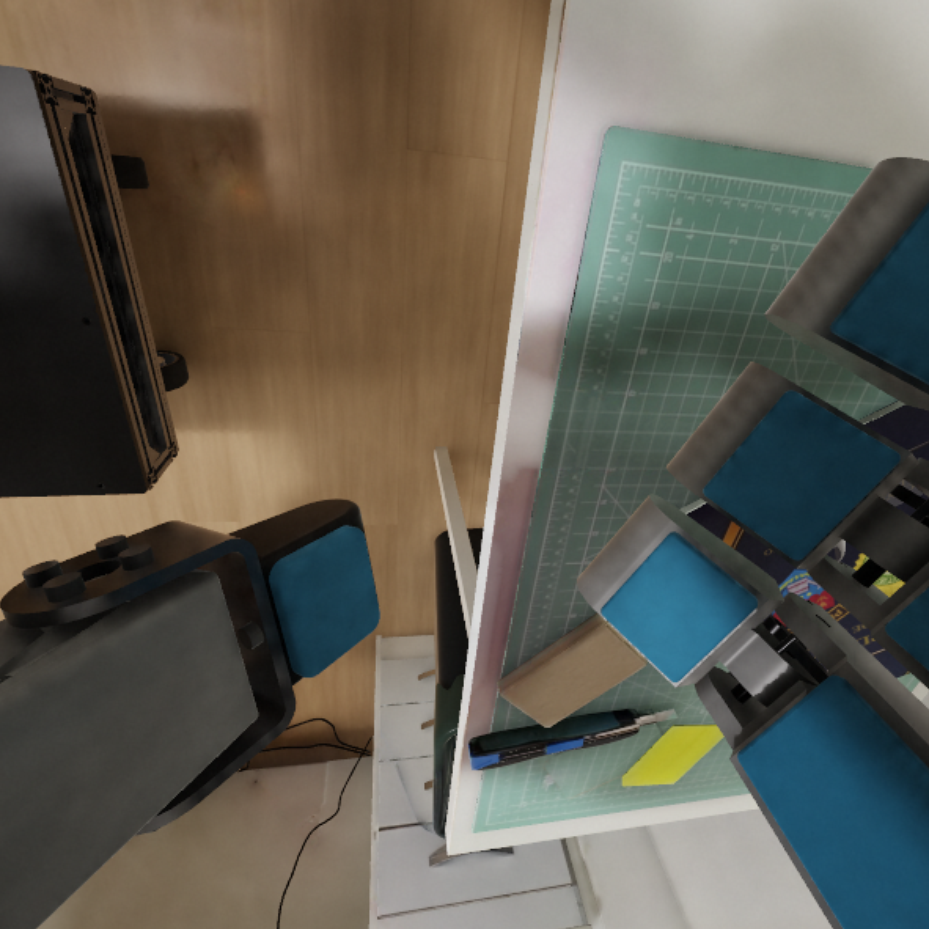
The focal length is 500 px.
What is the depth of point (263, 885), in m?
1.396
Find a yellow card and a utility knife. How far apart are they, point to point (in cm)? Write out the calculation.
Yellow card: pixel (678, 747), depth ≈ 49.1 cm
Utility knife: pixel (544, 739), depth ≈ 42.4 cm
Offset across the image ≈ 14.8 cm
Depth offset = 49.1 − 42.4 = 6.7 cm
Straight-line distance = √(offset across the image² + depth offset²) = √(14.8² + 6.7²) = 16.2 cm
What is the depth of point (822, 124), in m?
0.247
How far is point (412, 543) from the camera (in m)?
1.336
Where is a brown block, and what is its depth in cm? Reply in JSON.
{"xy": [585, 662], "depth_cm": 38.8}
